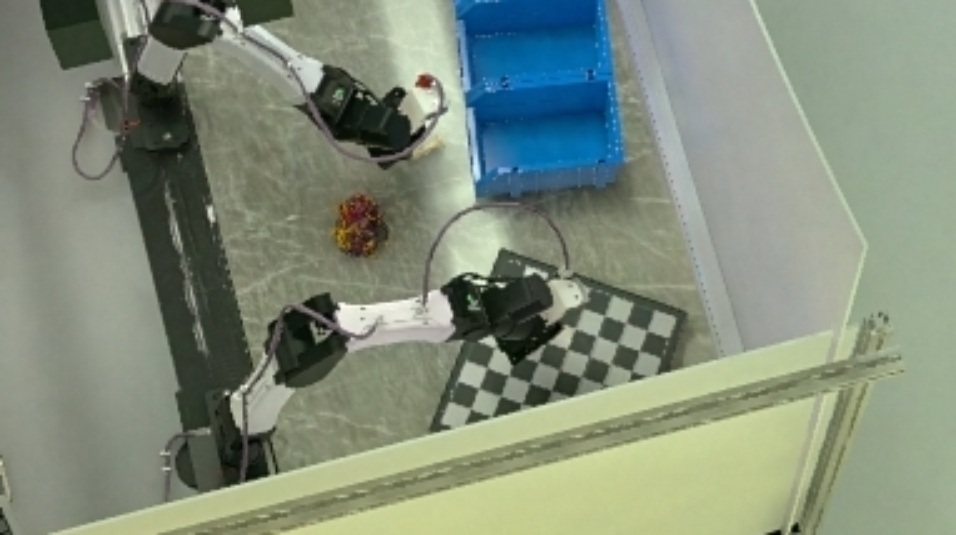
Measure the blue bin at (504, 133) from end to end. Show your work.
Real span ≈ 24.5 cm
Edges: (468, 144), (620, 127)
Apparent span = sqrt((620 - 468)^2 + (144 - 127)^2) = 153 px
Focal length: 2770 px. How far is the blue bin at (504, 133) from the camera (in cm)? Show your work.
Depth = focal length * real span / apparent span = 2770 * 24.5 / 153 = 443.6 cm
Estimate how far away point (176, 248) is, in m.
4.361
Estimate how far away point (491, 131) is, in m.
4.438
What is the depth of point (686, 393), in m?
3.502
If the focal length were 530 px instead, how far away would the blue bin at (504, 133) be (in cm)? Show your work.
Depth = focal length * real span / apparent span = 530 * 24.5 / 153 = 84.9 cm
